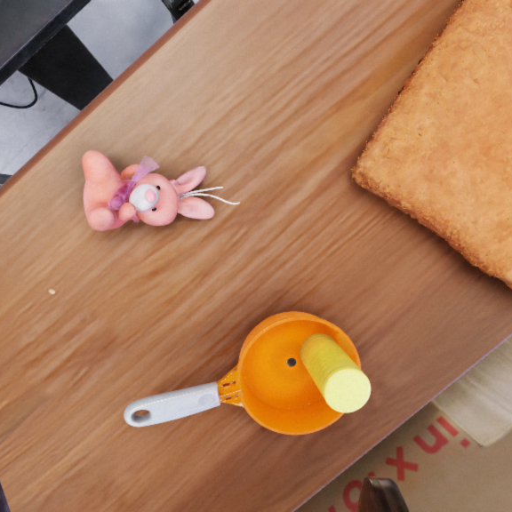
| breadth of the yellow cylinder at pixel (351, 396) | 3 cm |
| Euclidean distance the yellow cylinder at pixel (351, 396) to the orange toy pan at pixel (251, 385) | 8 cm |
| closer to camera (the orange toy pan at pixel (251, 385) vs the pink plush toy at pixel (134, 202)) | the pink plush toy |
